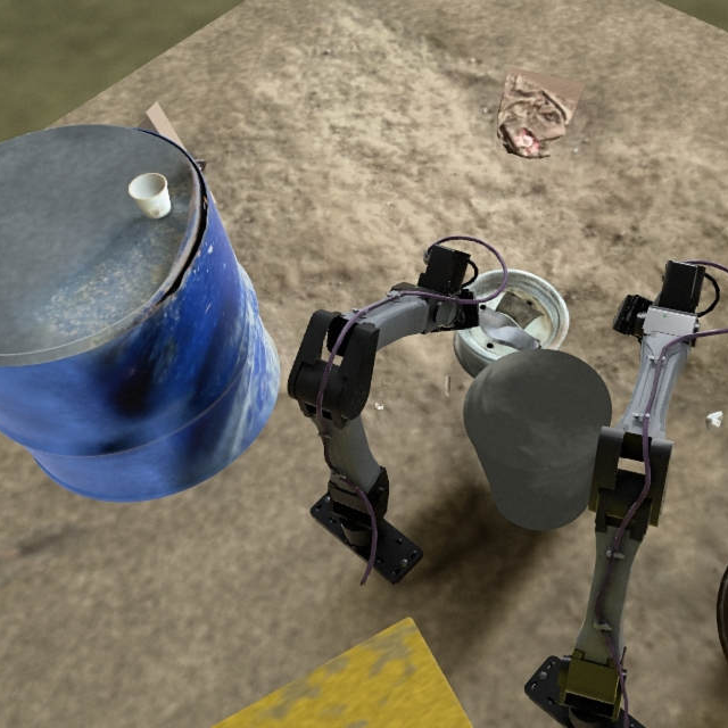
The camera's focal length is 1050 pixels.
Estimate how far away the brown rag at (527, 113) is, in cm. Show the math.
Physical span ≈ 16.2 cm
Edge pixels: (499, 106), (568, 124)
Span in the image = √((568 − 499)² + (124 − 106)²) = 71 px
Distance from the camera = focal length × physical span ÷ span in the image = 1050 × 16.2 ÷ 71 = 239.6 cm
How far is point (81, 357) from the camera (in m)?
1.36
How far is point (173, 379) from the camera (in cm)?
151.7
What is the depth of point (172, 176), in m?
1.53
